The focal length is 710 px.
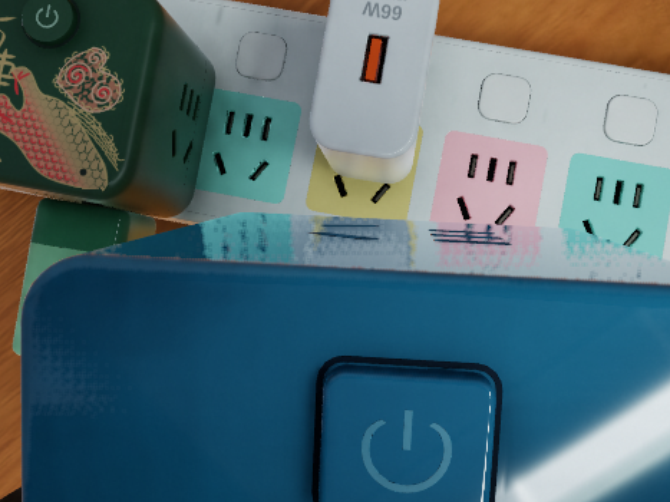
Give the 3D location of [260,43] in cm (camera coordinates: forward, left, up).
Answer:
(24.1, 2.5, 7.0)

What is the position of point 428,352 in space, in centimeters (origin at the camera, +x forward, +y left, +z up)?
(5.3, -0.7, -0.8)

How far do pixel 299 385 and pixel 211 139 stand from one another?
0.647 feet

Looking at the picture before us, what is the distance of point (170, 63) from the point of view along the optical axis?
0.197 m

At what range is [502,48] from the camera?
0.769ft

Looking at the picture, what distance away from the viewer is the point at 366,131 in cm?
18.5

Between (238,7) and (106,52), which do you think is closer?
(106,52)

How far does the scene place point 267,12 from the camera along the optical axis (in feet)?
0.796

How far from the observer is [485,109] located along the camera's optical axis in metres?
0.232

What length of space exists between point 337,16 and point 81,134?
0.073 m

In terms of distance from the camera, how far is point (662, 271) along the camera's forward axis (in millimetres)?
59

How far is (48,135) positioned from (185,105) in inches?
1.71

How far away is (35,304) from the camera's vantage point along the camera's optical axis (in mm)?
55

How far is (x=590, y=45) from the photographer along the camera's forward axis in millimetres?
260

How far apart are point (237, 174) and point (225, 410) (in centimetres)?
19.0

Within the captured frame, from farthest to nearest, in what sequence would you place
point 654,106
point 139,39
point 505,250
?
point 654,106
point 139,39
point 505,250

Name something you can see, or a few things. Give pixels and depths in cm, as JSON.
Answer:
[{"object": "white charger plug", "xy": [345, 125], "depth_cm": 18.5}, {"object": "dark green plug", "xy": [53, 114], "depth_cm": 18.7}]

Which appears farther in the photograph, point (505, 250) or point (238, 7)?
point (238, 7)
